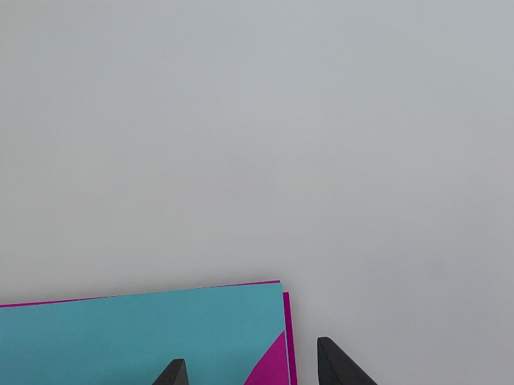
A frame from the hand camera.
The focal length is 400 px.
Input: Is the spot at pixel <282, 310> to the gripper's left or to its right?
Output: Right.
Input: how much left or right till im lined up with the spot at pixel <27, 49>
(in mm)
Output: Left 131 millimeters.
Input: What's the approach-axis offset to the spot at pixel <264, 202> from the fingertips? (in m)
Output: 0.081 meters.
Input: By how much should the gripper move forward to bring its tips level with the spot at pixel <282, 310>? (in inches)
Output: 1.3 inches.
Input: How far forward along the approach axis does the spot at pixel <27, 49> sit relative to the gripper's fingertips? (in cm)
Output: 18.3 centimeters.
